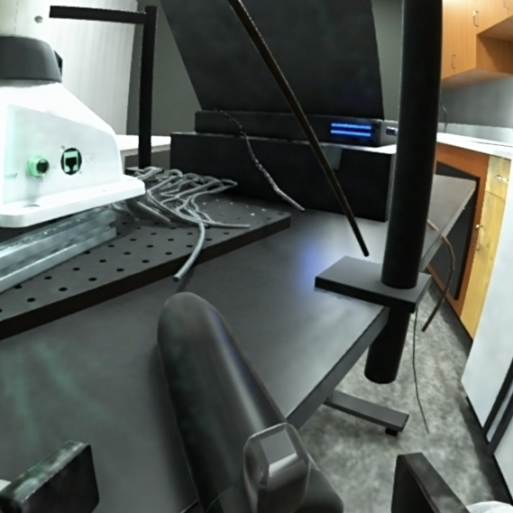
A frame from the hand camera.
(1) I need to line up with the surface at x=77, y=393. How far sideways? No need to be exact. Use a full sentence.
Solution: Taken left-right from the claw, the surface at x=77, y=393 is located 9 cm left.
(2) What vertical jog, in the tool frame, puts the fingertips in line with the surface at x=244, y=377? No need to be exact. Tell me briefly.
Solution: Move 2 cm up.
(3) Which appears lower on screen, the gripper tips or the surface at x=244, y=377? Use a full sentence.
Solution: In the picture, the gripper tips appear lower than the surface at x=244, y=377.
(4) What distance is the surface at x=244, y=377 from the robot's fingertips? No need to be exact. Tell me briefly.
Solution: Distance from the fingertips to the surface at x=244, y=377: 4 cm.
